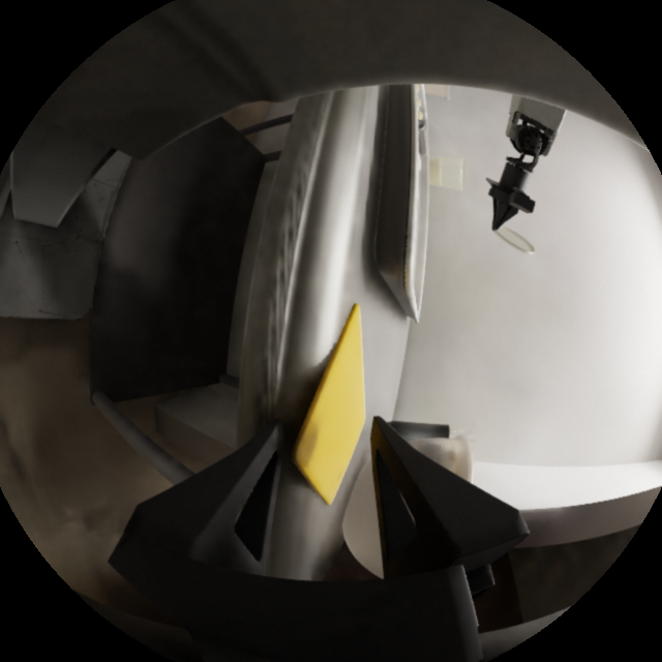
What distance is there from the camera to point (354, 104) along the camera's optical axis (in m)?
0.109

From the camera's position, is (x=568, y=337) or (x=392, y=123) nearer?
(x=392, y=123)

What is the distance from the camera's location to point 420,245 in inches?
21.58

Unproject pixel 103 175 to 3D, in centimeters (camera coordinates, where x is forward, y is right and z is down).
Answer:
(32.3, -51.3, -35.1)

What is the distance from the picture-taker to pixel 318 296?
0.370 feet

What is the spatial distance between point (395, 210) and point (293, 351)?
11.3 centimetres

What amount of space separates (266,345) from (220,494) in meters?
0.076

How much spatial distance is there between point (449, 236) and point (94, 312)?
3.412ft

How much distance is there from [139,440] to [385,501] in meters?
0.471

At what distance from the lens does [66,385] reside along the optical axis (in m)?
0.454

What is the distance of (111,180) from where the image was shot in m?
0.346

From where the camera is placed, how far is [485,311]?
26.50 inches

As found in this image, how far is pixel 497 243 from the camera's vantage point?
25.96 inches

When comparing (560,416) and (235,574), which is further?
(560,416)

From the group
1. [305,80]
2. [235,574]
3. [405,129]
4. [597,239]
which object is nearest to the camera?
[235,574]

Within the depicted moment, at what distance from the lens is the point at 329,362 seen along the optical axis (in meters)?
0.116

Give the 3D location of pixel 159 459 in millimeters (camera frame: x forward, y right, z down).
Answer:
(309, -281, 211)
